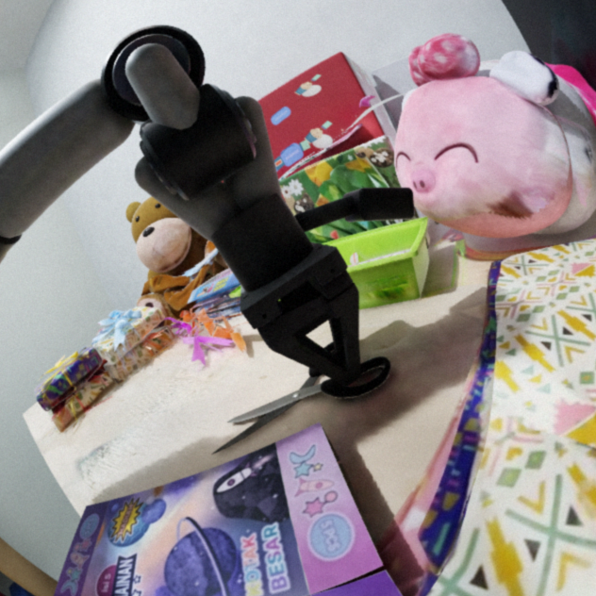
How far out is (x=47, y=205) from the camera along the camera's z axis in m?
0.15

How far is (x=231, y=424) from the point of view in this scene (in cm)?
25.4

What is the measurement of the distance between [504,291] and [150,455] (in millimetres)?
368

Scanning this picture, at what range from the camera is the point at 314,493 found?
4.92 inches

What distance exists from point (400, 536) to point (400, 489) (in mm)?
29

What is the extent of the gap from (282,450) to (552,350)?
0.18m

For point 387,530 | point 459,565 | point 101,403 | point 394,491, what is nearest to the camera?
point 459,565

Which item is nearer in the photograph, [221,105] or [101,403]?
[221,105]

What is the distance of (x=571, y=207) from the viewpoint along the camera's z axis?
0.22 metres

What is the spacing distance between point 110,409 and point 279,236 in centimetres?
42.0

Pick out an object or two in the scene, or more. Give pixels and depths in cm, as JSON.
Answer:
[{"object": "pink pig plush", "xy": [504, 166], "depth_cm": 21.9}, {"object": "orange ribbon strips", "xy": [240, 339], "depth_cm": 39.5}, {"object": "black handled scissors", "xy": [327, 387], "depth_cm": 23.5}, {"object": "wrapped gift", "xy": [62, 416], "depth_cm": 39.7}]

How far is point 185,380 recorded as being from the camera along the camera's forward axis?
391 mm

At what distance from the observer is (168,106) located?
0.406ft

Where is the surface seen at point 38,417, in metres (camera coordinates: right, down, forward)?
(-0.668, 0.308, 0.548)

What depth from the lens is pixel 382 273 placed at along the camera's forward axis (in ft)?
1.03

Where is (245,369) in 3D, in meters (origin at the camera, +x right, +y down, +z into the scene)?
(-0.061, 0.083, 0.347)

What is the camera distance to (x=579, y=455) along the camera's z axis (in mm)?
84

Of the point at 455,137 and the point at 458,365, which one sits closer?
the point at 458,365
